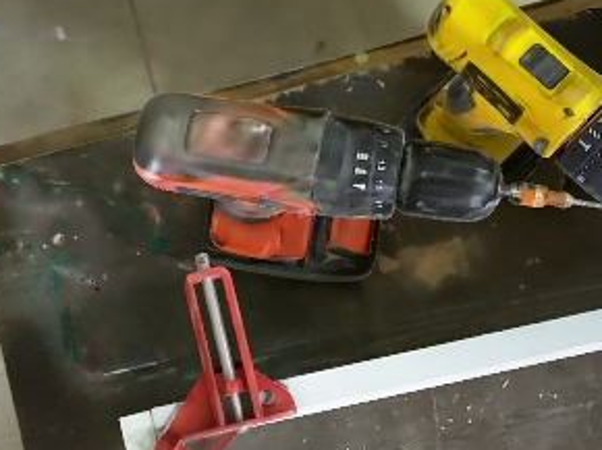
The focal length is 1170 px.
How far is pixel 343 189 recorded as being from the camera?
0.618m

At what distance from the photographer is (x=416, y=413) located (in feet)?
2.666

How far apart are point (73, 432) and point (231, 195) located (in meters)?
0.260

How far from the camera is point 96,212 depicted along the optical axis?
0.835 m

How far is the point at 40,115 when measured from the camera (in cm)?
176.5

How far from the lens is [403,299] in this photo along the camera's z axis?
827 millimetres

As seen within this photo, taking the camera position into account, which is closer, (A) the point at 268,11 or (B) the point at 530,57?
(B) the point at 530,57

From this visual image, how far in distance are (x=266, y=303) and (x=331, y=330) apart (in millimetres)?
49

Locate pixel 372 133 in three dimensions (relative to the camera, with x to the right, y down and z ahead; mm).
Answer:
(37, -48, 622)

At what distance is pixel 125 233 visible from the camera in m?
0.832

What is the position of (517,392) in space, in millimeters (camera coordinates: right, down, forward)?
(147, 115, 817)

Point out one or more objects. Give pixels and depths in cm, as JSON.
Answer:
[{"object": "yellow cordless drill", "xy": [532, 102], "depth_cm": 64.6}]

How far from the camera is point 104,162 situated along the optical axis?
84.2cm

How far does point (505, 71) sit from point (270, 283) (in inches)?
10.06

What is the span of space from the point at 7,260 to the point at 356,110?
0.274 meters

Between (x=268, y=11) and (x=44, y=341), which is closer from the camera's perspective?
(x=44, y=341)

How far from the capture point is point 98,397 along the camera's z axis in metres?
0.810
